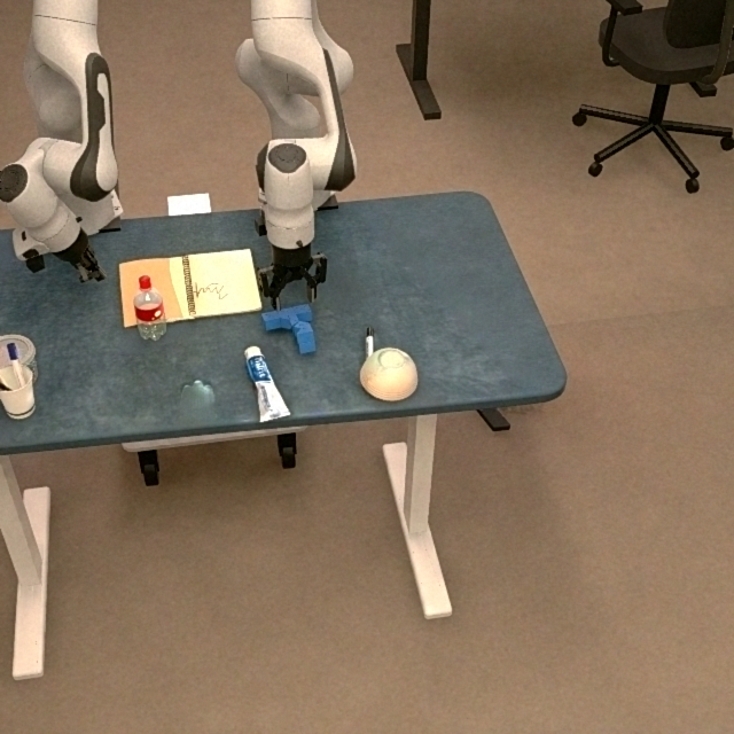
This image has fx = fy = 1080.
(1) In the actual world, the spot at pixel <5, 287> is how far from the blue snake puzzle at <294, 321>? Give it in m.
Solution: I get 0.64 m.
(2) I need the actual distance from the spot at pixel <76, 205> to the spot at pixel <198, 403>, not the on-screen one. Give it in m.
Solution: They're about 0.62 m apart.
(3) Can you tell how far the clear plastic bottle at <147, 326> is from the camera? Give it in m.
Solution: Close to 2.15 m.
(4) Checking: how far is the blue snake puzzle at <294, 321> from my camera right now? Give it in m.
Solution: Depth: 2.18 m.
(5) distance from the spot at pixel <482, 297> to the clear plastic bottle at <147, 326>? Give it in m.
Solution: Approximately 0.70 m.
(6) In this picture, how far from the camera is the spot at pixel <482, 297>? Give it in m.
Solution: Looks like 2.30 m.
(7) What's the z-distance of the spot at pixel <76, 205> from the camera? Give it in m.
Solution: Approximately 2.39 m.
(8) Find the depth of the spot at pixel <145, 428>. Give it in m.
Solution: 2.01 m.
